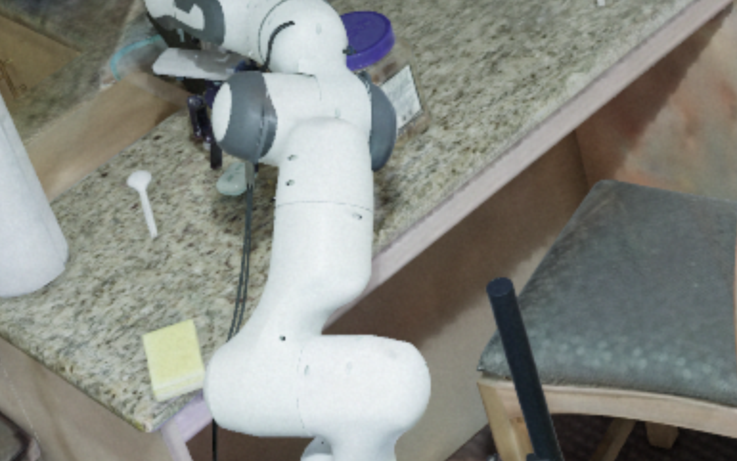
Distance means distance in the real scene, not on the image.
### Judging from the image, how far is the point at (157,293) from the point at (25,339)? Don't use digits.
nineteen centimetres

### Give me the depth of the yellow sponge at (173,352). Don't use digits.
two hundred fifty-four centimetres

### Guess how far the white plastic spoon at (140,186) is from the lens. Don't use digits.
two hundred eighty-seven centimetres

### need distance the point at (464,69) to the white plastic spoon at (140,186)
Don't use digits.
fifty centimetres

### How far into the scene is the white paper towel roll at (10,253), counting from the camera? Don't use digits.
two hundred seventy-one centimetres

### Estimate depth: the point at (25,339). Don't use digits.
two hundred sixty-eight centimetres

